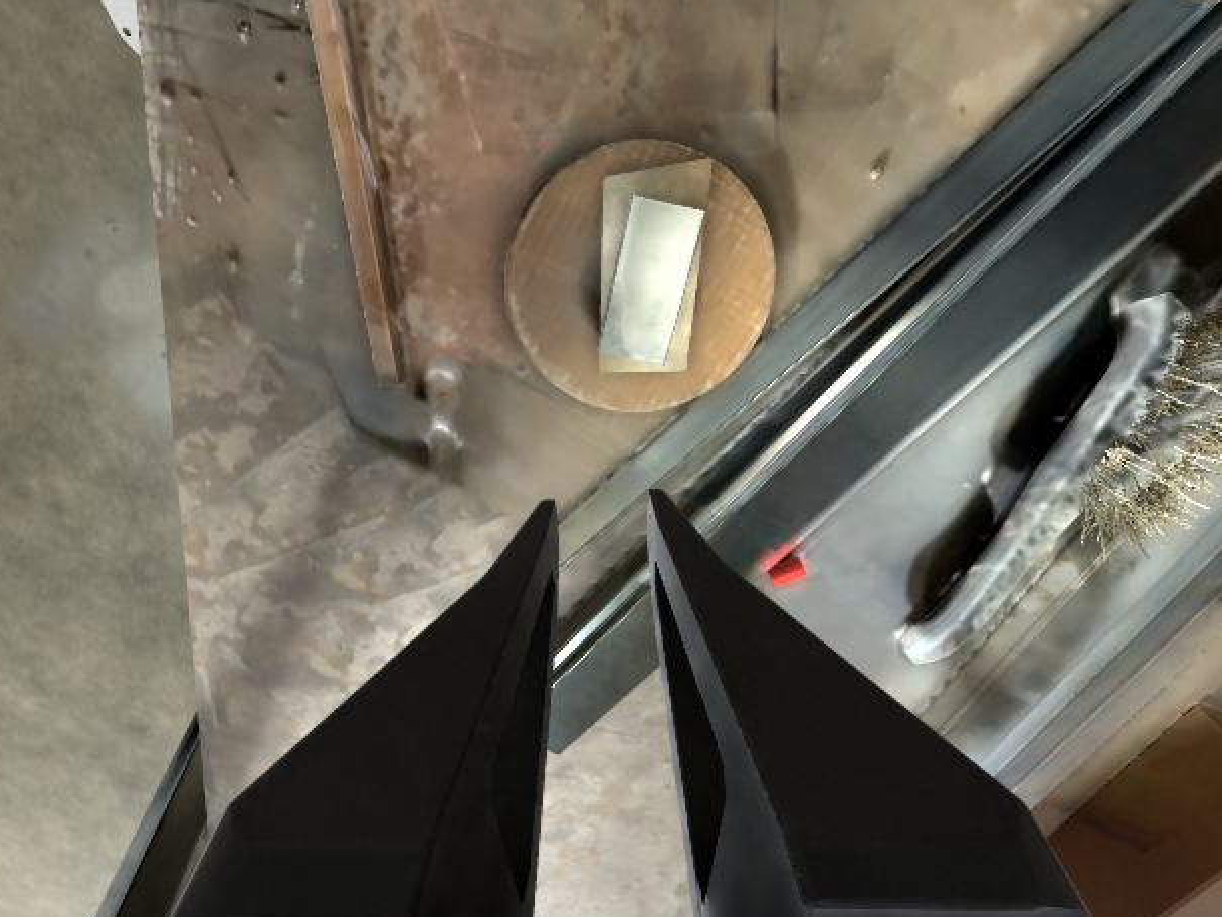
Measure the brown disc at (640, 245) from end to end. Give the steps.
Actual size ≈ 14.3 cm
Endpoints: (640, 139), (640, 412)
Size in the image = 412 - 139 = 273 px
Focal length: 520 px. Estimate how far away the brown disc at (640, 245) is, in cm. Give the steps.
Distance from the camera = focal length * actual size / size in the image = 520 * 14.3 / 273 = 27.2 cm
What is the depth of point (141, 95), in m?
1.083
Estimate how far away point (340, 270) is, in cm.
29.3
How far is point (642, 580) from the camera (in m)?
0.334
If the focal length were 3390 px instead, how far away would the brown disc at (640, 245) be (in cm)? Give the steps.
Distance from the camera = focal length * actual size / size in the image = 3390 * 14.3 / 273 = 177.6 cm
